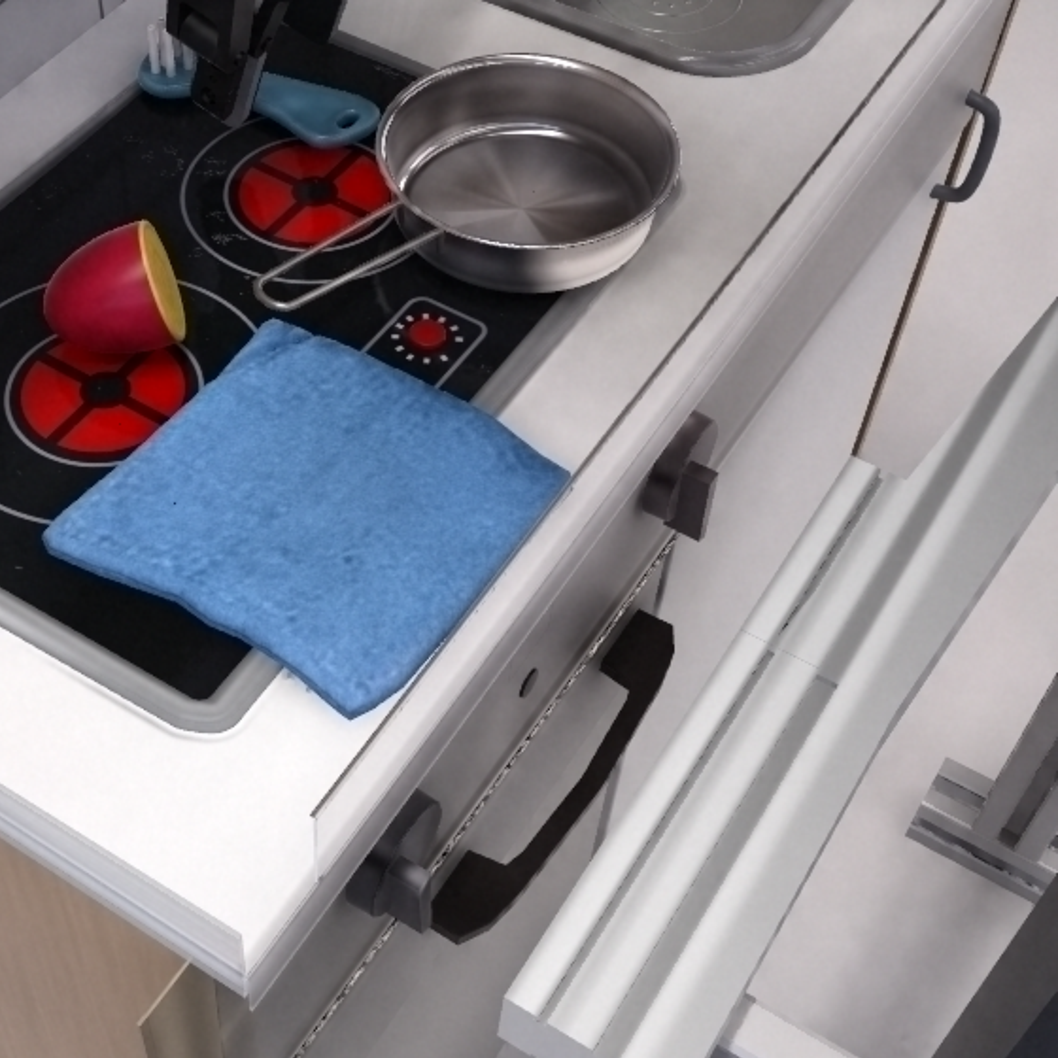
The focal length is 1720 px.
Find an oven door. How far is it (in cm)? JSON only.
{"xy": [647, 648], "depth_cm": 69.5}
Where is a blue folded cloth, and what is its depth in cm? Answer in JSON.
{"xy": [305, 520], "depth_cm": 49.8}
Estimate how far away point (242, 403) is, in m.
0.525
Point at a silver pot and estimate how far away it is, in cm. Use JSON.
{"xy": [539, 155], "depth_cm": 60.6}
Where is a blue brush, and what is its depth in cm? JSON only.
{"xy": [327, 116], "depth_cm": 61.3}
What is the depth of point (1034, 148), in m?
1.441
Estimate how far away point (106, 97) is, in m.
0.638
